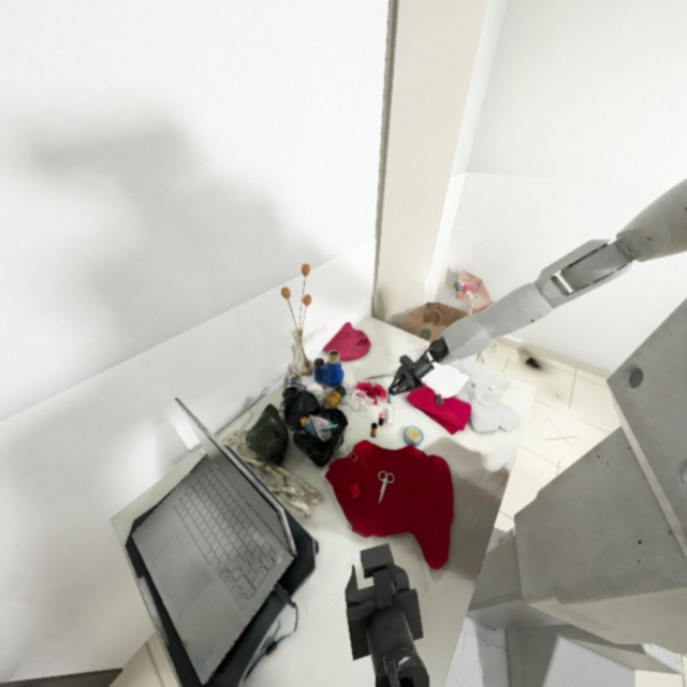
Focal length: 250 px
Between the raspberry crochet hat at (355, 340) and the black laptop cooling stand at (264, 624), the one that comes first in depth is the black laptop cooling stand.
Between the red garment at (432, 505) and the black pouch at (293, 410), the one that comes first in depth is the red garment.
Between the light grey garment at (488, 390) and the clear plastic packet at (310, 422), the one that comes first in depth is the clear plastic packet.
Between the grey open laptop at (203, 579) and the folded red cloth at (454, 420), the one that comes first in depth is the grey open laptop.
